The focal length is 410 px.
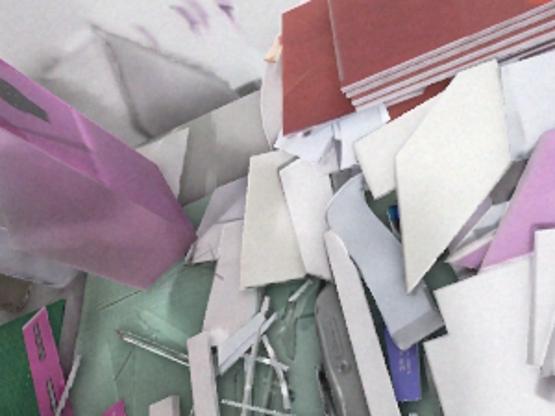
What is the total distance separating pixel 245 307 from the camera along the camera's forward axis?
1.555 ft

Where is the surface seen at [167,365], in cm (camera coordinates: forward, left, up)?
(51.1, 11.6, -18.2)

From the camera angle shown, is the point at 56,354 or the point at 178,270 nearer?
the point at 178,270

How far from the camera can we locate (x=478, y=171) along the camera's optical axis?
0.349 metres

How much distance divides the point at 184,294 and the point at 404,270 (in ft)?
0.953

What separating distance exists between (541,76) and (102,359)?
0.597m

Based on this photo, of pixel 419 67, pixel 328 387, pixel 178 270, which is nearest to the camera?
pixel 328 387

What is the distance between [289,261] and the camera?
18.05 inches

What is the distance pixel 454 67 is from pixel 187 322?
0.416 meters

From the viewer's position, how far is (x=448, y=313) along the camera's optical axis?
1.016 ft

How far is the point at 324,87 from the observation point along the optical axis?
0.488 m

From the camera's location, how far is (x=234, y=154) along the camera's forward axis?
2.026 ft

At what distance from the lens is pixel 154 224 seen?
20.71 inches

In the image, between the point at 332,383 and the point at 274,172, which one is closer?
the point at 332,383

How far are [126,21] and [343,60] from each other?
38.0 cm

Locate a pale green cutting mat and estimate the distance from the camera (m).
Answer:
(178,311), 0.539 m

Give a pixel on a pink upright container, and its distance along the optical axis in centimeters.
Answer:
[86,180], 46.0 centimeters

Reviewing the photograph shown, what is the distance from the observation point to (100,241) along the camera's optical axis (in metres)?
0.509

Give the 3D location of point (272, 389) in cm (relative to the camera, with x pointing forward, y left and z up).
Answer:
(41.8, -0.1, -18.2)
